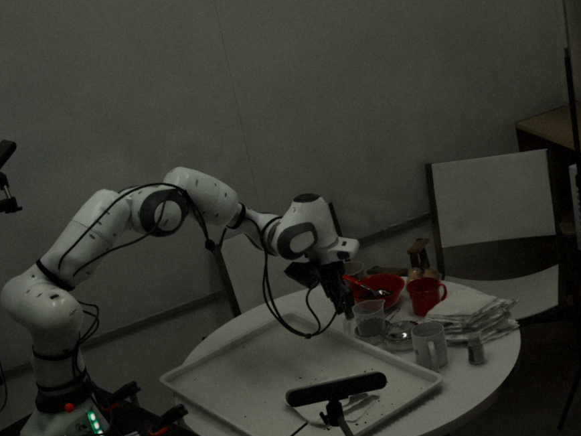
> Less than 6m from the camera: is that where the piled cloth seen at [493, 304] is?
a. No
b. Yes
b
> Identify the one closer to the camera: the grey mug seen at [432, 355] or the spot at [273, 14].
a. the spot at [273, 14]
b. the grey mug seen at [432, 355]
b
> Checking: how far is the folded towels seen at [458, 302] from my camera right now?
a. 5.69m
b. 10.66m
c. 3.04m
c
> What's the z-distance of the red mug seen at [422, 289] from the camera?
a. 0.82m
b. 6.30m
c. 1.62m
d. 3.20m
d
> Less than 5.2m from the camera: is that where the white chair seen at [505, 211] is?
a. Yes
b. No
a
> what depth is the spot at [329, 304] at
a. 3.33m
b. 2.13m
a
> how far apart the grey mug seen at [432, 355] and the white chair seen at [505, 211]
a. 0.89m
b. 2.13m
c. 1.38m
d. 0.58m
c
